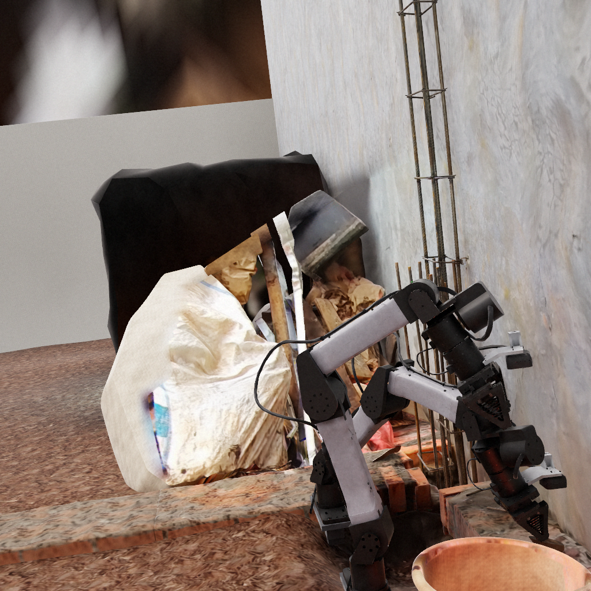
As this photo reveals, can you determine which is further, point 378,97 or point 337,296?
point 337,296

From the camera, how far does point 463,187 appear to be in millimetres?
1987

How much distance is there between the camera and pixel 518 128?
160.6cm

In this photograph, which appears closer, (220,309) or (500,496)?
(500,496)

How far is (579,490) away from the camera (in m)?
1.566

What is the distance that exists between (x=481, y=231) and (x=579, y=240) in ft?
1.639

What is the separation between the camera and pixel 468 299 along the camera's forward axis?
1341 mm

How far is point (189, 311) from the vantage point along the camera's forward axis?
104.15 inches

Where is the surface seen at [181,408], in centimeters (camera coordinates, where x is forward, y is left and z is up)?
(245.0, 34.9, -34.5)

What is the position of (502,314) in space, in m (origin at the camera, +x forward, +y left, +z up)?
(1.334, -0.346, -0.031)

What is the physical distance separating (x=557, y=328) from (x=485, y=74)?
22.88 inches

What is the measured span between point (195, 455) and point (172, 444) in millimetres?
84

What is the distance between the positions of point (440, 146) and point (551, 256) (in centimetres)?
68.2

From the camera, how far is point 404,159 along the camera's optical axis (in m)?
2.521

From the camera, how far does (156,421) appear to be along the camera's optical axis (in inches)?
95.33

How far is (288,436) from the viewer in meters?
2.519

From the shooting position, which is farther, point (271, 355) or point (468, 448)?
point (271, 355)
